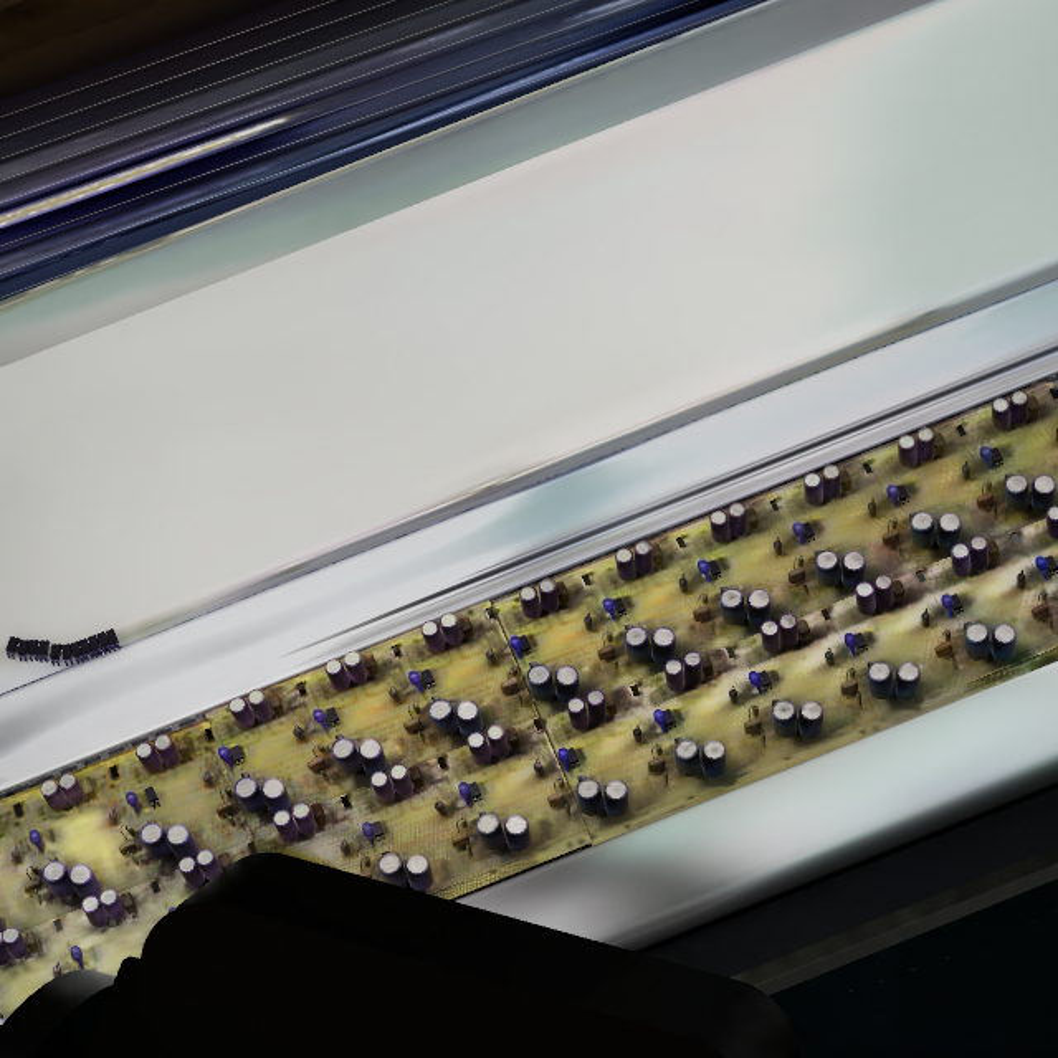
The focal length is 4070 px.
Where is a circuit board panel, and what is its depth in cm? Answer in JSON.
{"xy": [981, 475], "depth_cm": 203.7}
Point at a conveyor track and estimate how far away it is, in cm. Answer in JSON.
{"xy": [268, 642], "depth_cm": 204.5}
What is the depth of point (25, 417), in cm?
212.4
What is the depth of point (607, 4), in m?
2.156
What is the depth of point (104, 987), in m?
1.256
